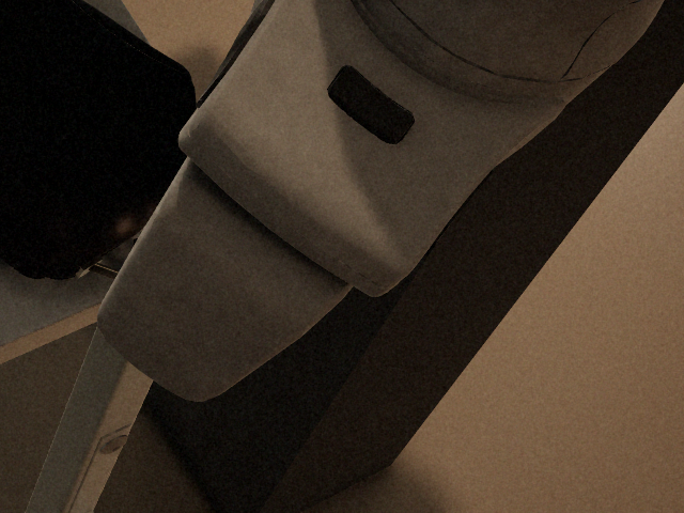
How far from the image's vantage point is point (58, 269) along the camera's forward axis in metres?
0.609

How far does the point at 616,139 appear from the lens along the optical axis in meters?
1.080

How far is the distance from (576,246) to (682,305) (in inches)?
3.96

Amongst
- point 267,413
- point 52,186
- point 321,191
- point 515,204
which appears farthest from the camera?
point 267,413

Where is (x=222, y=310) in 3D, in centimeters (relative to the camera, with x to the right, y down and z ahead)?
(-3.0, 1.3, 49.3)

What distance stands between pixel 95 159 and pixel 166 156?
0.024 meters

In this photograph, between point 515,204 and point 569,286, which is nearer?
point 515,204

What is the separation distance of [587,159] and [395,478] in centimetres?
47.4

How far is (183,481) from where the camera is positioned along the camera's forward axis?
144.1cm

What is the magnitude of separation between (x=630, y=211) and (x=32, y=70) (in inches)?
43.96

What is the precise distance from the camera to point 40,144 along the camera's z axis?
60.7 centimetres

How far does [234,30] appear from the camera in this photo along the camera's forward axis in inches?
65.10

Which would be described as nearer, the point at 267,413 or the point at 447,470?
the point at 267,413

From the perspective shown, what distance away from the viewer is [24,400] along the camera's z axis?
4.712 feet

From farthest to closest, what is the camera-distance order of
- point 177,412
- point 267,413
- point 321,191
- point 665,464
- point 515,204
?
point 665,464 > point 177,412 > point 267,413 > point 515,204 > point 321,191

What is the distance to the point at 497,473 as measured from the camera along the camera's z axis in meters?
1.518

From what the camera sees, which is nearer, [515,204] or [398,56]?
[398,56]

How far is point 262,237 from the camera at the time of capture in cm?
48.3

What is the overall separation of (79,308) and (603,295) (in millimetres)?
1048

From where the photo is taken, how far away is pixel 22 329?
614 mm

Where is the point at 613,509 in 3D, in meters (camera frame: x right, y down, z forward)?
(0.210, 0.195, 1.532)

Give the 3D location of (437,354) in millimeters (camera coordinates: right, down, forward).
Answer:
(61, 63, 1272)

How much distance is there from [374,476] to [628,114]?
51.2cm
